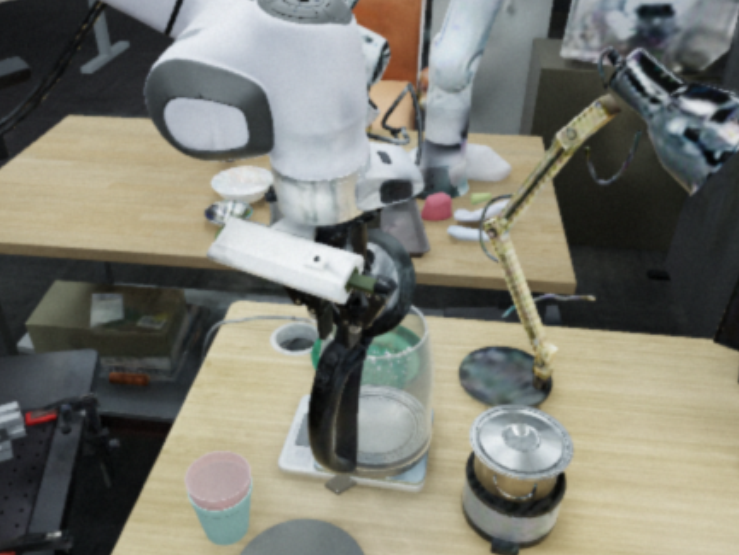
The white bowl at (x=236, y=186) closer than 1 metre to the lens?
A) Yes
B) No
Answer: B) No
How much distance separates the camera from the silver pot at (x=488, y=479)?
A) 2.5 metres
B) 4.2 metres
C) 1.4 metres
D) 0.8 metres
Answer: D) 0.8 metres
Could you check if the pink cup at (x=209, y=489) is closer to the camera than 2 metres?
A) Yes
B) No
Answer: A) Yes
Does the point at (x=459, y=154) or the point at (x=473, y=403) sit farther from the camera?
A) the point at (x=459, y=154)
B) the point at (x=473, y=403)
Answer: A) the point at (x=459, y=154)
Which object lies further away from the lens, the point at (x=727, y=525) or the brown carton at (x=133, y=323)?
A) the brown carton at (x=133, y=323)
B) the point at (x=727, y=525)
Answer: A) the brown carton at (x=133, y=323)
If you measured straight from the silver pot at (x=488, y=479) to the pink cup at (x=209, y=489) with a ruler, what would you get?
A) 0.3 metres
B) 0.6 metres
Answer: A) 0.3 metres
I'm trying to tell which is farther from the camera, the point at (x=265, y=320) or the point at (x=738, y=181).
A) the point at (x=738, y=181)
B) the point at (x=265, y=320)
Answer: A) the point at (x=738, y=181)
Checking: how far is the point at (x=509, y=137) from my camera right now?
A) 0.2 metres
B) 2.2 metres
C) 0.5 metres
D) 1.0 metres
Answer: B) 2.2 metres
